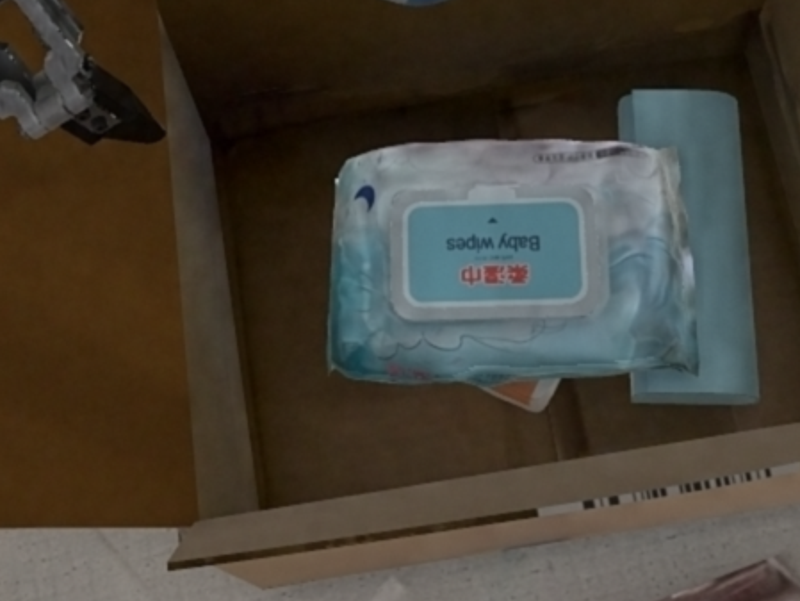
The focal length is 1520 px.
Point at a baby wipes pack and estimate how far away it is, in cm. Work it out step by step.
Location: (412, 293)
Endpoints: (331, 263), (693, 263)
Span in the image = 693 − 331 = 362 px
True span ≈ 16.7 cm
Distance = focal length × true span / span in the image = 1520 × 16.7 / 362 = 70.1 cm
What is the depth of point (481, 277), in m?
0.691
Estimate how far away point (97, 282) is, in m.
0.581
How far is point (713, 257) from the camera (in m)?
0.734
